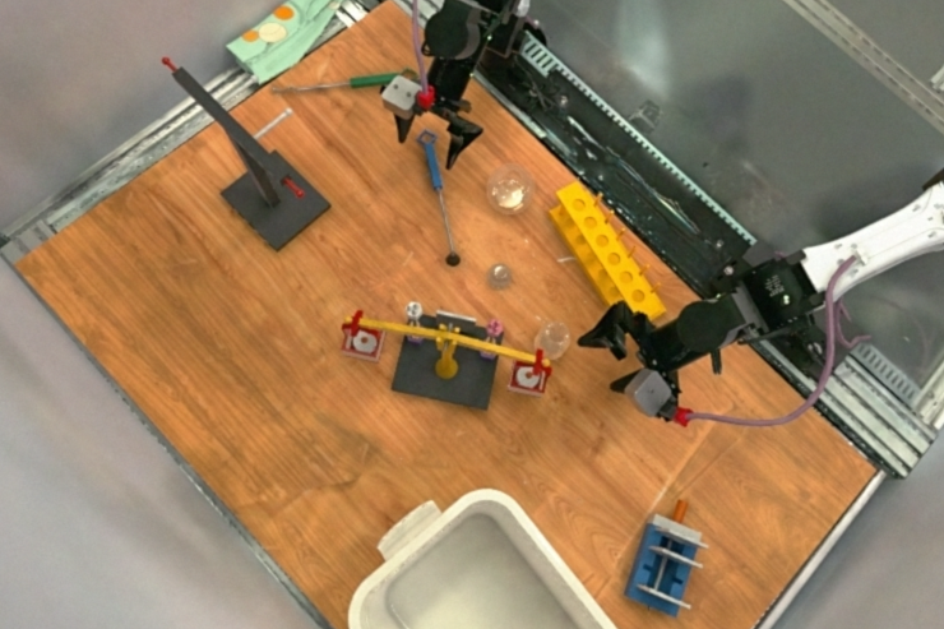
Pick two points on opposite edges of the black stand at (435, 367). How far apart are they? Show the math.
True size: about 14.3 cm
Endpoints: (398, 360), (493, 380)
Size in pixels = sqrt((493 - 398)^2 + (380 - 360)^2) = 97 px
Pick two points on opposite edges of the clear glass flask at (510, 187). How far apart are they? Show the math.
True size: about 7.9 cm
Endpoints: (510, 163), (510, 214)
Size in pixels = 214 - 163 = 51 px
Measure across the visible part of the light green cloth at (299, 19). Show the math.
True size: about 8.3 cm
Endpoints: (286, 1), (315, 40)
Size in pixels = sqrt((315 - 286)^2 + (40 - 1)^2) = 49 px
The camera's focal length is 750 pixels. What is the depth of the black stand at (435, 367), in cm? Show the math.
Depth = focal length * true size / size in pixels = 750 * 14.3 / 97 = 110.6 cm
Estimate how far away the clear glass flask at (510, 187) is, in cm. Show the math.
Depth = focal length * true size / size in pixels = 750 * 7.9 / 51 = 116.2 cm
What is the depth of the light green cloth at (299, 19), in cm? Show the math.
Depth = focal length * true size / size in pixels = 750 * 8.3 / 49 = 127.0 cm
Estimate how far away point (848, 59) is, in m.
1.351
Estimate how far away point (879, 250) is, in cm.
82.1
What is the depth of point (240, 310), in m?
1.107
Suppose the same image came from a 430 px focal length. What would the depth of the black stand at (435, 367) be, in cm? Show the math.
Depth = focal length * true size / size in pixels = 430 * 14.3 / 97 = 63.4 cm
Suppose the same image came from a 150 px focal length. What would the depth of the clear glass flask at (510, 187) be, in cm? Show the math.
Depth = focal length * true size / size in pixels = 150 * 7.9 / 51 = 23.2 cm
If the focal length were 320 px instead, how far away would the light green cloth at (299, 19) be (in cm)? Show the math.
Depth = focal length * true size / size in pixels = 320 * 8.3 / 49 = 54.2 cm
